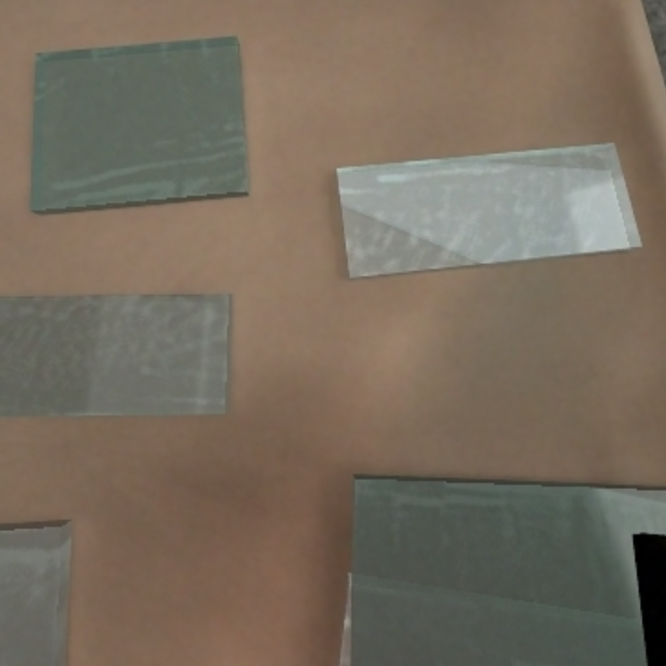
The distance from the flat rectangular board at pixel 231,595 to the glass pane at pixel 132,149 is 107 mm.
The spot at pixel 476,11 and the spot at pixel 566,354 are 96 mm apart.
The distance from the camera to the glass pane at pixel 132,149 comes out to 76 mm.
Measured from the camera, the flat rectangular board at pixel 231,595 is 80 mm away.
